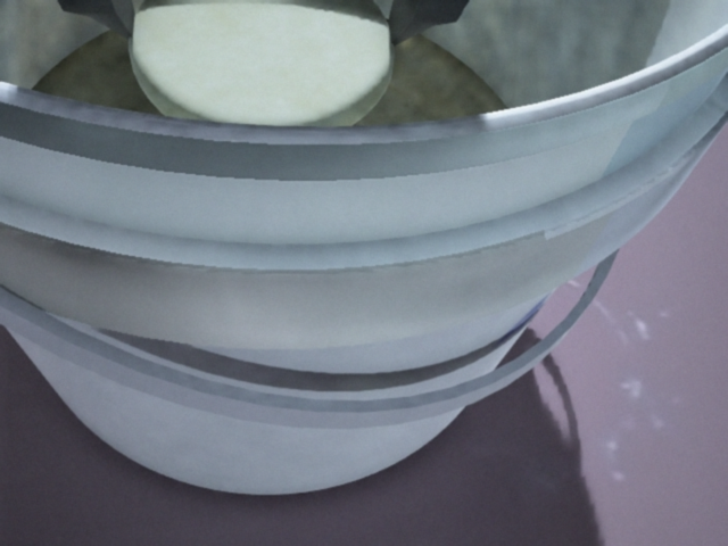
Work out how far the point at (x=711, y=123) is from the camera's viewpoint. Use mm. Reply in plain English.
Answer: Along the camera's viewing axis, the point at (x=711, y=123) is 126 mm out.
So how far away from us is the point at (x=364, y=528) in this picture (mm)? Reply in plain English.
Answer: The picture puts the point at (x=364, y=528) at a depth of 238 mm.
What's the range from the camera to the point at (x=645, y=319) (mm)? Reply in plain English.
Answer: The estimated depth of the point at (x=645, y=319) from the camera is 289 mm.
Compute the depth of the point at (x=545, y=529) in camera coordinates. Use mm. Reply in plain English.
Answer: As far as I can tell, the point at (x=545, y=529) is 243 mm from the camera.
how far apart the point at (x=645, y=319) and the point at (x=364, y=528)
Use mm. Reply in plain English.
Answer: A string stretched from the point at (x=645, y=319) to the point at (x=364, y=528) would measure 132 mm.
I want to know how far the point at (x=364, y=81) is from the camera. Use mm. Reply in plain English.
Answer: Looking through the camera, the point at (x=364, y=81) is about 213 mm away.
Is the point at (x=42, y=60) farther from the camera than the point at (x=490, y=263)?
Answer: yes
